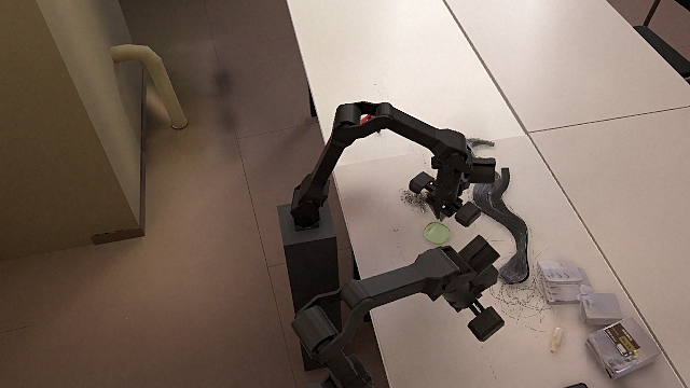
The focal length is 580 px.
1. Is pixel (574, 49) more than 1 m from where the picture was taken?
yes
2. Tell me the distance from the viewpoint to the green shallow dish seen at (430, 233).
1.51 m
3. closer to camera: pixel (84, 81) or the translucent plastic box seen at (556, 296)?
the translucent plastic box seen at (556, 296)
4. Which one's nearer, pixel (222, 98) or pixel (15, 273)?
pixel (15, 273)
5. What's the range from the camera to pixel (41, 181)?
2.14 m
